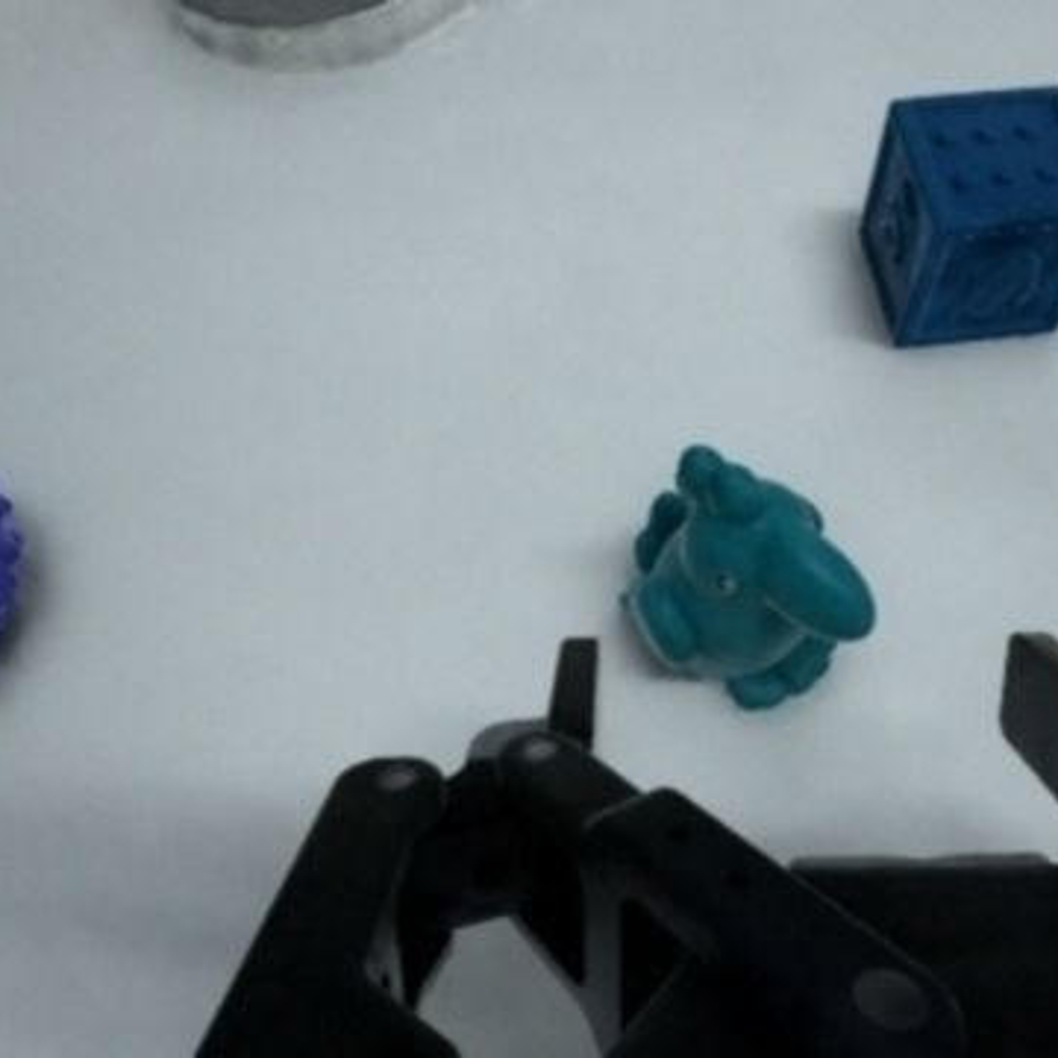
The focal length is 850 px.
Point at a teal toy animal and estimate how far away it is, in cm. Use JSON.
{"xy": [786, 603], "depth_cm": 18.3}
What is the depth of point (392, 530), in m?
0.261
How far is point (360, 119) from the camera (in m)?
0.349
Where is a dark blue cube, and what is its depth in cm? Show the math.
Position in the image: (1035, 216)
Endpoints: (980, 91), (1005, 337)
Span in pixels = sqrt((1005 - 980)**2 + (337 - 91)**2) = 247 px
True span ~ 7.5 cm
Depth = focal length * true span / span in pixels = 850 * 7.5 / 247 = 25.8 cm
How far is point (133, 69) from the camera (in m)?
0.371
